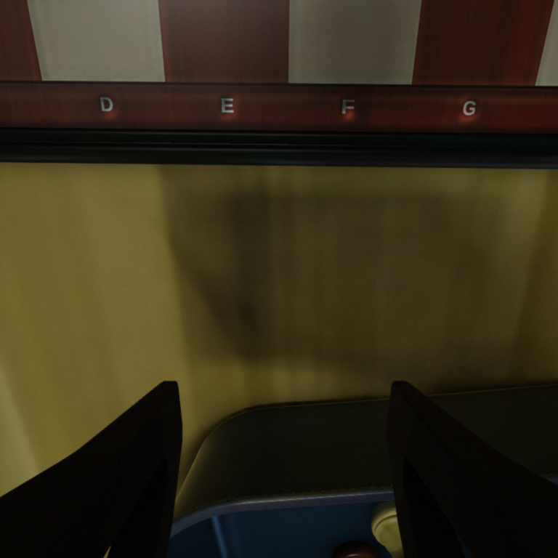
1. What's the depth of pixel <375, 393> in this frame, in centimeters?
24.2 cm
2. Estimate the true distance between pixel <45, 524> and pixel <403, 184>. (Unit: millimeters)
166 mm
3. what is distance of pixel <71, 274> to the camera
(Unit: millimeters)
215 mm
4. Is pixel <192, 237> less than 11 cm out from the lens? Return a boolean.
false
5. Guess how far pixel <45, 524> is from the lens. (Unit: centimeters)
5.7 cm
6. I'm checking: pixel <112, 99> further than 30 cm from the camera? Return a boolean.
false
